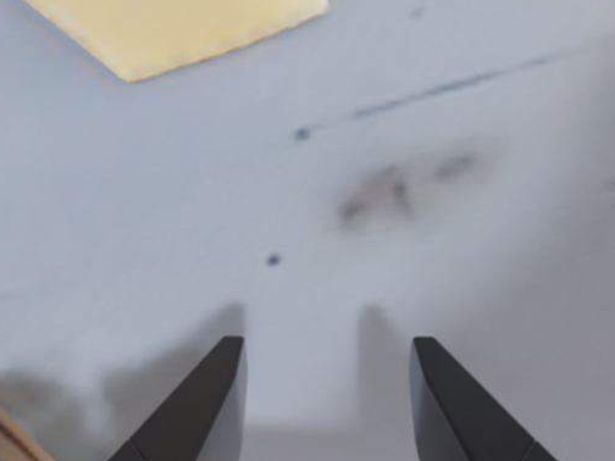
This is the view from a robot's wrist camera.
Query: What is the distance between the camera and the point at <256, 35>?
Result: It's 0.146 m away.
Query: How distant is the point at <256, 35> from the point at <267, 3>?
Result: Around 0.007 m.
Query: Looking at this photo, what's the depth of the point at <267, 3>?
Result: Estimated at 0.142 m.
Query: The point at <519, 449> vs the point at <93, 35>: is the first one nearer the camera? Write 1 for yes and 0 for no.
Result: 1
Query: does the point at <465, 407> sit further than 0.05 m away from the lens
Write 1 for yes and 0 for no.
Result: 1
